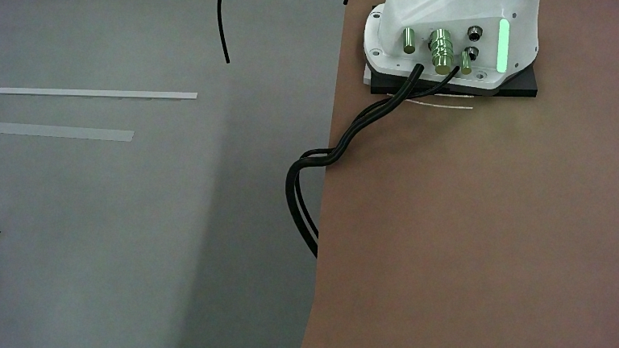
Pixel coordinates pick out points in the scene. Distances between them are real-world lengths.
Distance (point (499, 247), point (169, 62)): 5 feet.
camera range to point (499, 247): 2 feet.
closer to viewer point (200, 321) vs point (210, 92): Point (200, 321).
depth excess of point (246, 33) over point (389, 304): 5 feet.
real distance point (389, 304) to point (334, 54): 5 feet.
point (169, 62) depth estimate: 7 feet.
